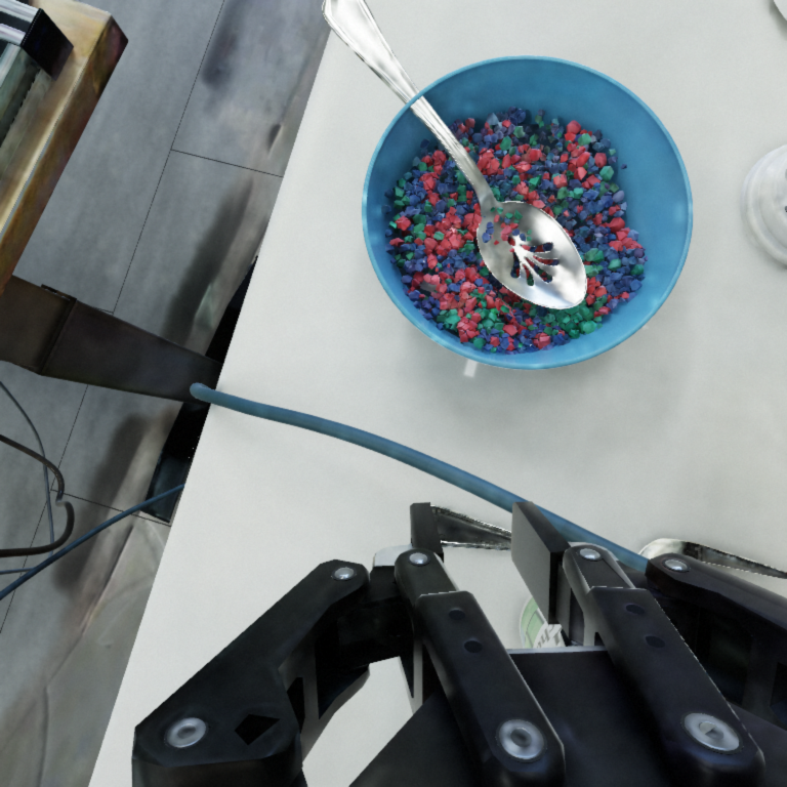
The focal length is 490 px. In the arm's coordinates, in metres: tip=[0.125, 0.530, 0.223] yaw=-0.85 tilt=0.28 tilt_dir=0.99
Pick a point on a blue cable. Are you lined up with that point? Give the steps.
Blue cable: pixel (454, 479)
Going straight down, the gripper lands at: (442, 493)
Gap right in the picture ≈ 0.001 m
Gap up in the picture ≈ 0.014 m
Picture right, in the arm's axes = (cos(yaw), sin(yaw)) = (cos(-0.85), sin(-0.85)) = (0.660, -0.751)
Picture up, in the arm's axes = (-sin(yaw), cos(yaw)) = (0.751, 0.660)
Move = gap right × picture right + gap up × picture up = 0.001 × (0.660, -0.751) + 0.014 × (0.751, 0.660) = (0.011, 0.008) m
New position = tip + move = (0.125, 0.530) + (0.011, 0.008) = (0.136, 0.538) m
Length of the move = √(0.011² + 0.008²) = 0.014 m
Lined up (within 0.02 m)? 0.014 < 0.02, so yes
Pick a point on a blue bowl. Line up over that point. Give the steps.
Blue bowl: pixel (646, 184)
Going straight down, the gripper lands at: (442, 493)
Gap right in the picture ≈ 0.120 m
Gap up in the picture ≈ 0.176 m
Picture right, in the arm's axes = (cos(yaw), sin(yaw)) = (cos(-0.85), sin(-0.85)) = (0.660, -0.751)
Picture up, in the arm's axes = (-sin(yaw), cos(yaw)) = (0.751, 0.660)
Move = gap right × picture right + gap up × picture up = 0.120 × (0.660, -0.751) + 0.176 × (0.751, 0.660) = (0.211, 0.026) m
New position = tip + move = (0.125, 0.530) + (0.211, 0.026) = (0.336, 0.556) m
Length of the move = √(0.211² + 0.026²) = 0.213 m
Already lined up (within 0.02 m)? 0.213 ≥ 0.02, so no
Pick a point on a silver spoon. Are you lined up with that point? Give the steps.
Silver spoon: pixel (563, 287)
Going straight down, the gripper lands at: (442, 493)
Gap right in the picture ≈ 0.072 m
Gap up in the picture ≈ 0.119 m
Picture right, in the arm's axes = (cos(yaw), sin(yaw)) = (cos(-0.85), sin(-0.85)) = (0.660, -0.751)
Picture up, in the arm's axes = (-sin(yaw), cos(yaw)) = (0.751, 0.660)
Move = gap right × picture right + gap up × picture up = 0.072 × (0.660, -0.751) + 0.119 × (0.751, 0.660) = (0.137, 0.024) m
New position = tip + move = (0.125, 0.530) + (0.137, 0.024) = (0.262, 0.554) m
Length of the move = √(0.137² + 0.024²) = 0.139 m
Lined up (within 0.02 m)? 0.139 ≥ 0.02, so no
